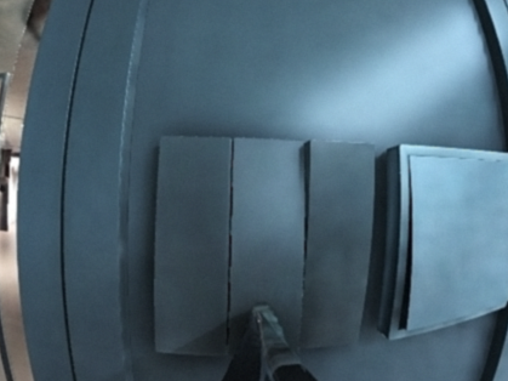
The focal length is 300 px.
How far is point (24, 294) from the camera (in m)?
0.107
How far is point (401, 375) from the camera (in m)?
0.112
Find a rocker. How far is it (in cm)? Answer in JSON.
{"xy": [181, 288], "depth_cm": 10.6}
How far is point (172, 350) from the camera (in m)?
0.101
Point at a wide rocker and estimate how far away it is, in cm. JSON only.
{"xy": [472, 210], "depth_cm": 10.8}
